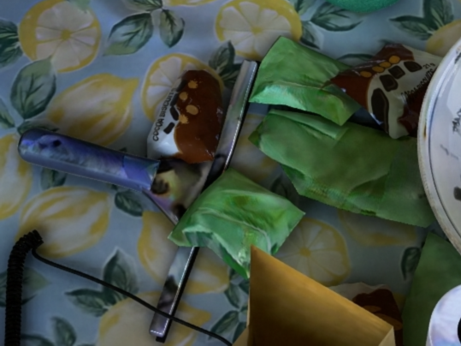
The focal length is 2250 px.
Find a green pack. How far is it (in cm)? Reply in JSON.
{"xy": [240, 213], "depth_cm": 189.6}
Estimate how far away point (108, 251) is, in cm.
191.4
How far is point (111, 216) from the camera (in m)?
1.931
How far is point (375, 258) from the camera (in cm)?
192.1
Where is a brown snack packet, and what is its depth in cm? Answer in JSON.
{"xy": [187, 134], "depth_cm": 193.3}
